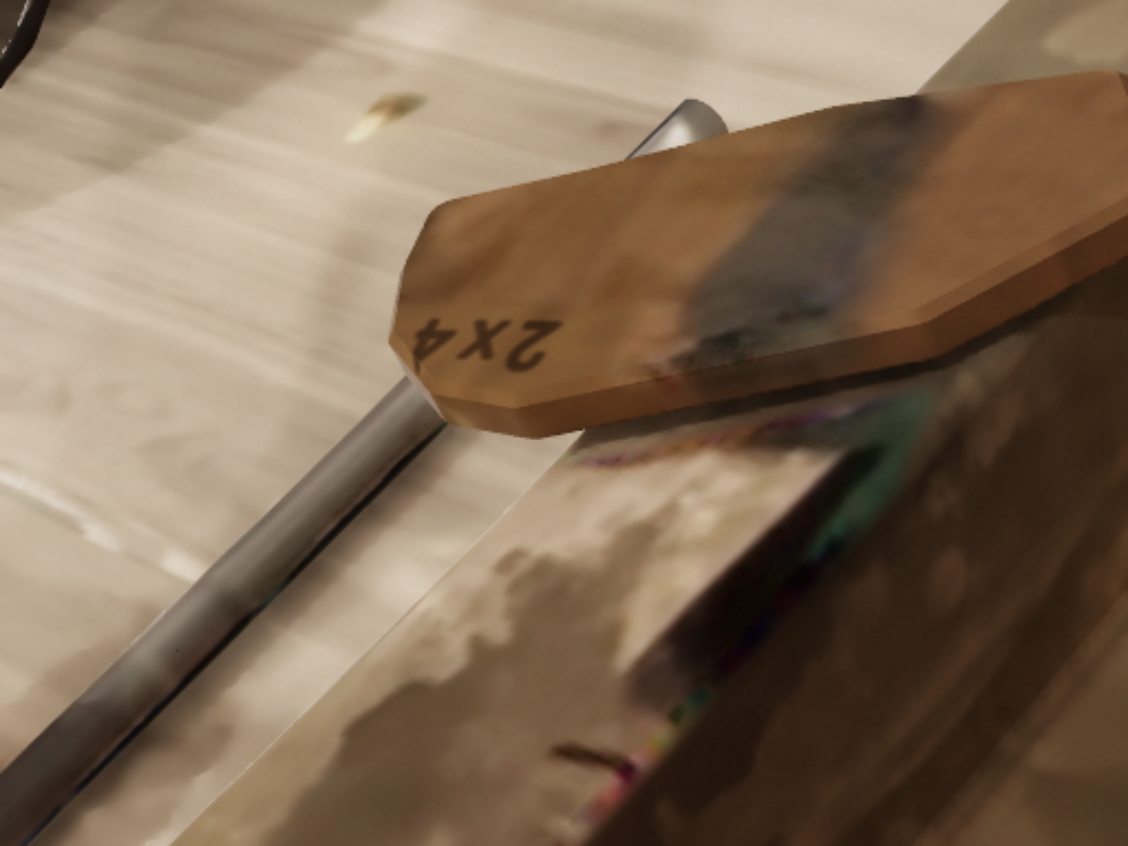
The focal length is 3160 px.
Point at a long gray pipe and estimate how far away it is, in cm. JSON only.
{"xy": [197, 637], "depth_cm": 97.9}
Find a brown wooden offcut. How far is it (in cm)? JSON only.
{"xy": [751, 310], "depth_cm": 70.3}
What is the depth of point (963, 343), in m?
0.686
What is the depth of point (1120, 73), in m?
0.721
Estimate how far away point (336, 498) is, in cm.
100.7
